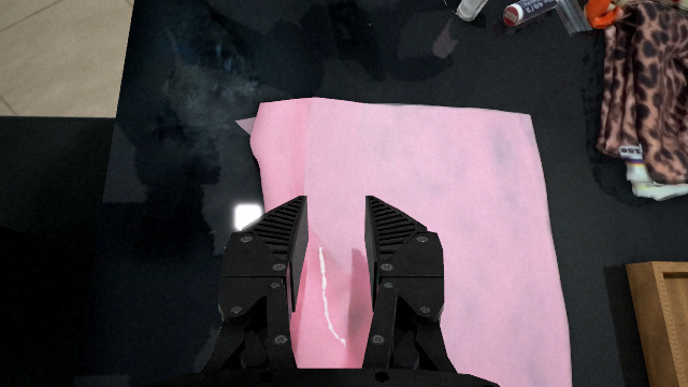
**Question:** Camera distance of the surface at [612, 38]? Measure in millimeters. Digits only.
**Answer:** 407

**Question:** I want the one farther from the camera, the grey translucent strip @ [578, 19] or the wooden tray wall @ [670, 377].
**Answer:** grey translucent strip

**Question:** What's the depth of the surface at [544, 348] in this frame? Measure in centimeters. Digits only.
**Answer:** 30.9

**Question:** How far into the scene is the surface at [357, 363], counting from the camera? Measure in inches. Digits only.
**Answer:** 10.4

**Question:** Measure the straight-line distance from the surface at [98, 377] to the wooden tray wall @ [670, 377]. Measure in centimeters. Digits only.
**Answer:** 41.1

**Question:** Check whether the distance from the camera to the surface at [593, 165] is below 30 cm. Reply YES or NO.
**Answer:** NO

